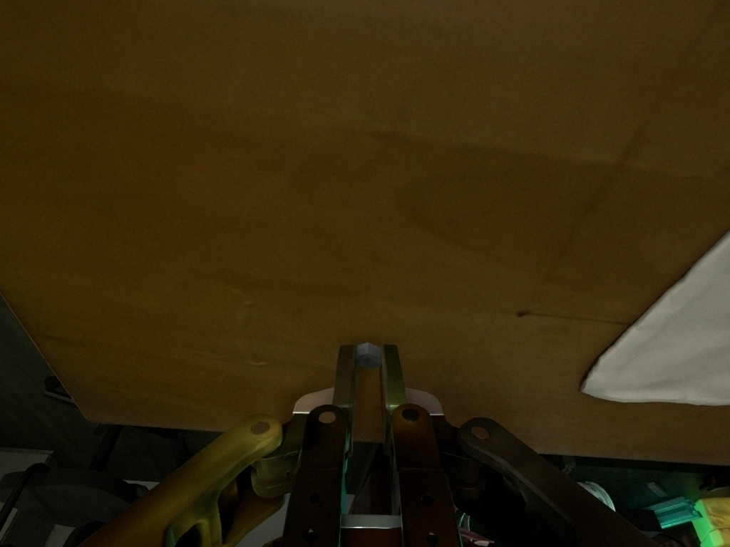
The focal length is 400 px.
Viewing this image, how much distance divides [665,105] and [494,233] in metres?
0.062

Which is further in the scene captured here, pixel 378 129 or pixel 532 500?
pixel 378 129

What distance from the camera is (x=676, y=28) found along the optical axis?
10.6cm

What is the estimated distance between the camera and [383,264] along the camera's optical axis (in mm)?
163

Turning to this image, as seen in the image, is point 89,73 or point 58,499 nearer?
point 89,73

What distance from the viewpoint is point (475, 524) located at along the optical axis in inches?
25.44

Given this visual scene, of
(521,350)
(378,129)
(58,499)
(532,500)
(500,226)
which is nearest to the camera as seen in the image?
(532,500)

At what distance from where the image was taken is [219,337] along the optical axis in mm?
197

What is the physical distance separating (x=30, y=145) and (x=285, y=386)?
0.156 m

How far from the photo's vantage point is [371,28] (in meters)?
0.106

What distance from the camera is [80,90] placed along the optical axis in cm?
11.6

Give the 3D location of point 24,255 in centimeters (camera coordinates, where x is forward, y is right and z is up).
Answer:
(16.0, -13.5, 0.7)

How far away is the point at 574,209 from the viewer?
14.5cm

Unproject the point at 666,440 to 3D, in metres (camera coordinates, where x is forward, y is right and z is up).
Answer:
(0.275, 0.205, -0.114)

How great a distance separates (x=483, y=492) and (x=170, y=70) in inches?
6.03

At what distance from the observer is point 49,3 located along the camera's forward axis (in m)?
0.102

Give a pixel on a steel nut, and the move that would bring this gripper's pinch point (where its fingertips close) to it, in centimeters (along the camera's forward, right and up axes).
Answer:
(373, 360), offset (-0.3, 0.2, 0.3)

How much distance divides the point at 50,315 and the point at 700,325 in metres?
0.298
